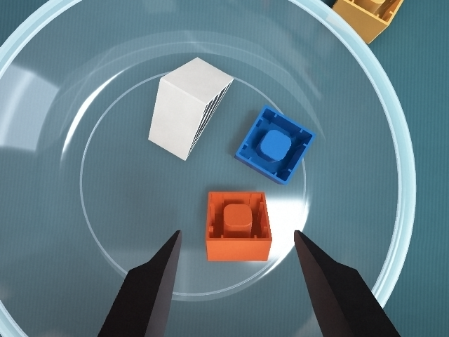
The fingertips lie closer to one of the blue building block seen at column 287, row 139 and the triangle block seen at column 191, row 81: the blue building block.
The spot at column 292, row 141 is located 6.4 cm from the end effector's fingertips.
The side-to-side move that centers the gripper on the spot at column 287, row 166 is 3.1 cm to the right.
